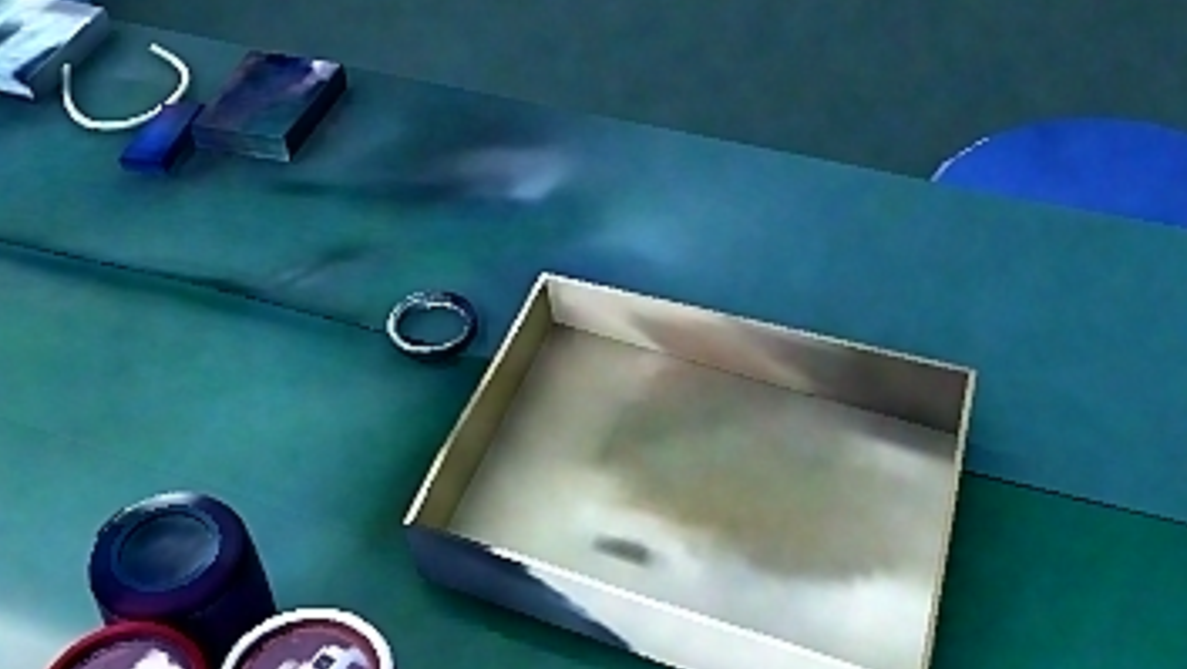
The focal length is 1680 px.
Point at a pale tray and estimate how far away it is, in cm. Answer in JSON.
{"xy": [687, 516], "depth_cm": 83.9}
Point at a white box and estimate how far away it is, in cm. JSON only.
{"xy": [8, 52], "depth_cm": 116.5}
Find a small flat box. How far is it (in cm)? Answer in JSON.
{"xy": [294, 89], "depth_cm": 109.6}
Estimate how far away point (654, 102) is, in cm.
231.6
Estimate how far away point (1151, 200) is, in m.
1.40
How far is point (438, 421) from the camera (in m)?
0.91
